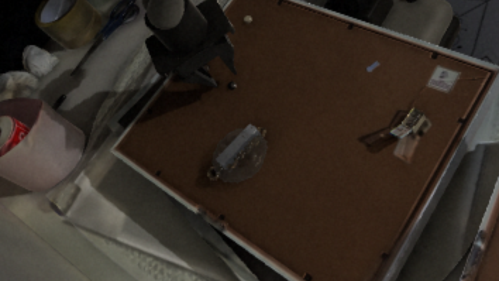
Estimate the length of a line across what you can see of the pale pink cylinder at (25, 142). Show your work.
Real size ≈ 12.4 cm
Opposite edges: (7, 179), (45, 103)
Apparent size = √((45 - 7)² + (179 - 103)²) = 85 px
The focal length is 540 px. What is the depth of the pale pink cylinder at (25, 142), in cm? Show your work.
Depth = focal length · real size / apparent size = 540 · 12.4 / 85 = 78.8 cm
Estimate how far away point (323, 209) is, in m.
0.599
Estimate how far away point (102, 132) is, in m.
0.844
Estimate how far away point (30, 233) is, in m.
0.761
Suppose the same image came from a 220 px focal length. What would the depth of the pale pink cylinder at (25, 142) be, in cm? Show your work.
Depth = focal length · real size / apparent size = 220 · 12.4 / 85 = 32.1 cm
